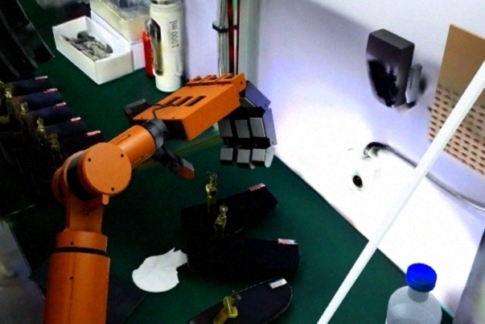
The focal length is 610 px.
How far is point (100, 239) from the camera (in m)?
0.746
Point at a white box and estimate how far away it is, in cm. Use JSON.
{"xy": [121, 64], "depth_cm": 160.1}
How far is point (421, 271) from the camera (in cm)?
79.8
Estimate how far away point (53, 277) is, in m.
0.721
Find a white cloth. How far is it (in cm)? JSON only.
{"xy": [162, 267], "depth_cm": 106.2}
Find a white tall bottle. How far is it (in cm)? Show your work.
Position in the image: (166, 64)
Endpoints: (148, 48), (184, 46)
Size in pixels = √((184 − 148)² + (48 − 46)²) = 36 px
Physical size ≈ 8.8 cm
Distance = focal length × physical size ÷ size in pixels = 610 × 8.8 ÷ 36 = 149.1 cm
